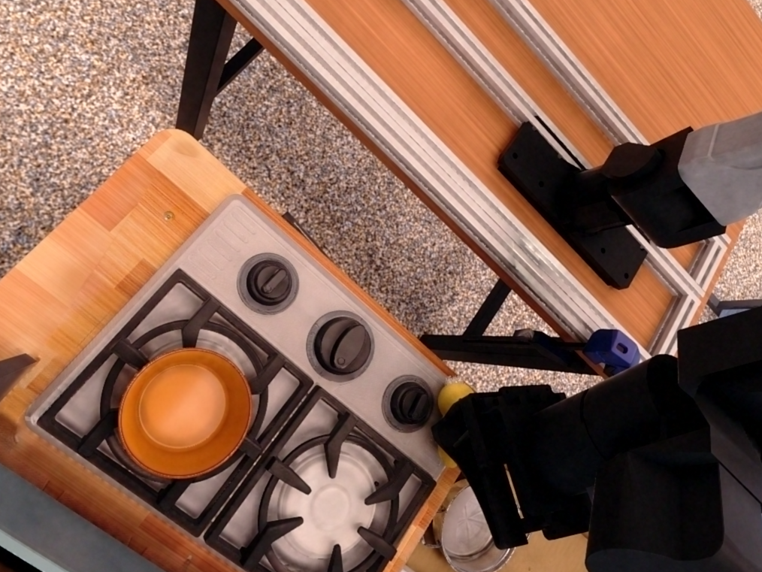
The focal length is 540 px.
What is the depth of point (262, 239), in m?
0.426
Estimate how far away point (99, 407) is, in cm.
37.1
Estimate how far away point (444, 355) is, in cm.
98.3
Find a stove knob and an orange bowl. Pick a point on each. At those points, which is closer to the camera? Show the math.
Stove knob: at (331, 346), depth ≈ 42.7 cm
Orange bowl: at (179, 417), depth ≈ 37.0 cm
Comparison: 37.0 < 42.7
Answer: orange bowl
